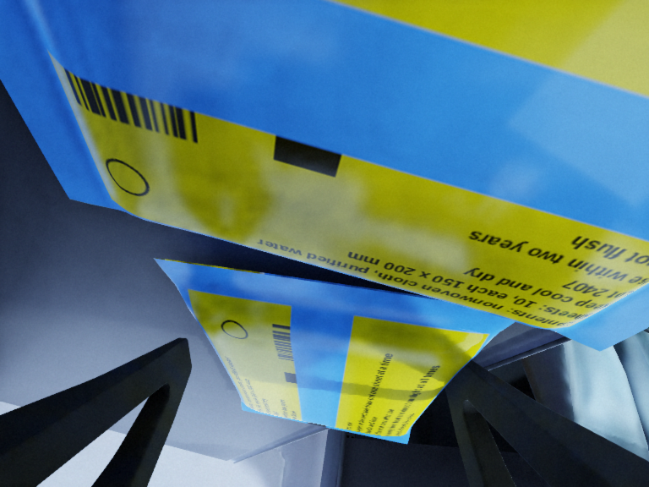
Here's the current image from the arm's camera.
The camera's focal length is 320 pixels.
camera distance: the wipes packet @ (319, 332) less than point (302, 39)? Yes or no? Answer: no
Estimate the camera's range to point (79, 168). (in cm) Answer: 6.4
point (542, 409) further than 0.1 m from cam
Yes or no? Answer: no
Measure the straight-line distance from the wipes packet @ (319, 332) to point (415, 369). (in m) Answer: 0.029
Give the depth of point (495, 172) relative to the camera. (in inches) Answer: 1.6
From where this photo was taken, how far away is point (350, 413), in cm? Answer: 12.9
